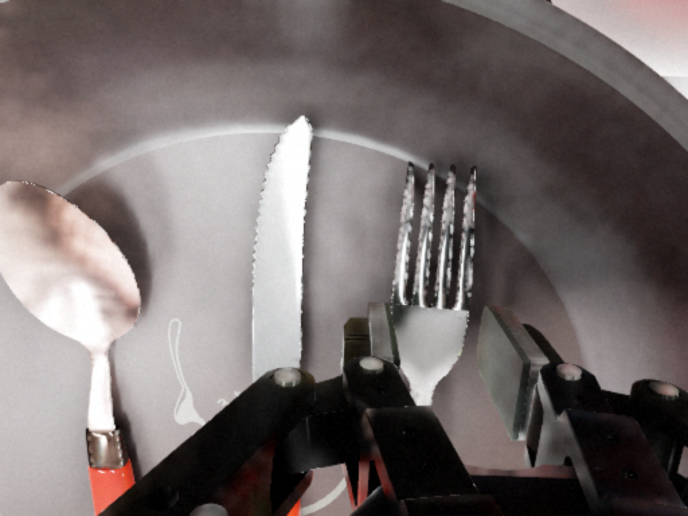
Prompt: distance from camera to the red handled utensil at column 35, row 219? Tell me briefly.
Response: 159 millimeters, roughly.

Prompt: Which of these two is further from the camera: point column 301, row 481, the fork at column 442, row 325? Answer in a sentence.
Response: The fork at column 442, row 325 is deeper.

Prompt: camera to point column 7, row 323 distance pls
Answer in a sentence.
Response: It's 189 millimeters away.

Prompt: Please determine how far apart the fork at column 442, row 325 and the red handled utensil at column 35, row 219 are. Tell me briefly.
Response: roughly 122 millimeters

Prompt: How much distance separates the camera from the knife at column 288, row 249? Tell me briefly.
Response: About 176 millimeters from the camera.

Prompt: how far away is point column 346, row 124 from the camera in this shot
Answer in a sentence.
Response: Its depth is about 167 millimeters.

